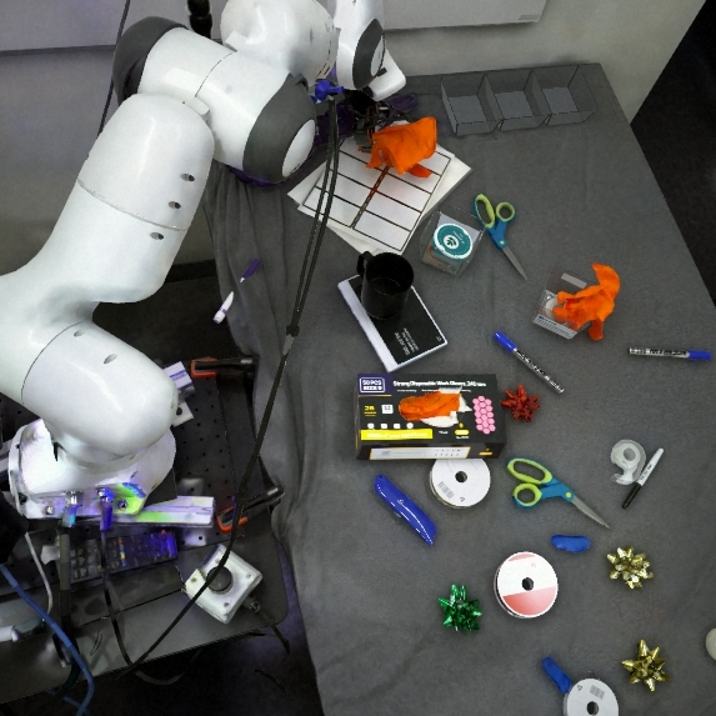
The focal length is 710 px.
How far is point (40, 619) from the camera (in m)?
0.987
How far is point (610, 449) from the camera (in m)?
1.277
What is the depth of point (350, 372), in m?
1.240
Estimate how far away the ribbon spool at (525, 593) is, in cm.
107.6
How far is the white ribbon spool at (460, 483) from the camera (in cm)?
121.5
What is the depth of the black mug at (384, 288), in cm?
126.1
